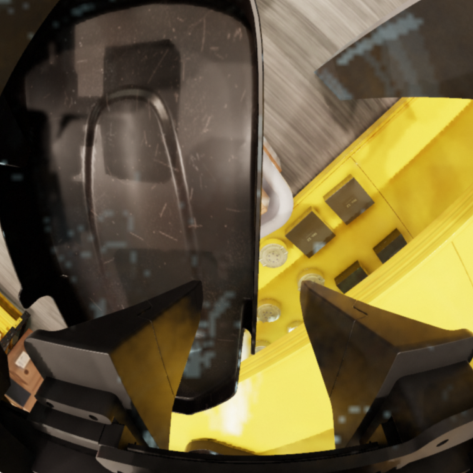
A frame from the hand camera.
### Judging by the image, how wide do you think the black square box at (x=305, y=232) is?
roughly 122mm

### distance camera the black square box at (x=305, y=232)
It's 841mm away.

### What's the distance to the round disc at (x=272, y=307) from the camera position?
About 987mm from the camera.

